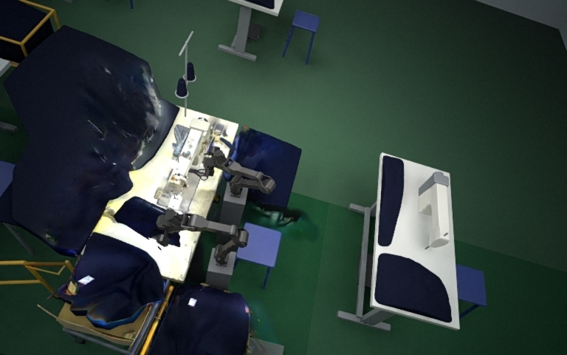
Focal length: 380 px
Please identify which of the blue stool at (262, 242) and the white sewing machine at (176, 188) is nearest the camera.
a: the white sewing machine b: the blue stool
a
Compared with the point at (312, 287), is the point at (229, 275) closer to the camera?
a: No b: Yes
b
i need the depth for the point at (194, 296)
a: 0.2 metres b: 1.0 metres c: 0.5 metres d: 2.2 metres
d
does the point at (266, 181) exceed 4.1 metres in distance from the camera
a: No b: Yes
a
Is the point at (156, 63) nearer to the camera than the point at (281, 339), or the other way round?
a: the point at (281, 339) b: the point at (156, 63)
a
Give me the depth of the point at (242, 78).
a: 0.8 metres b: 4.0 metres c: 1.8 metres
b
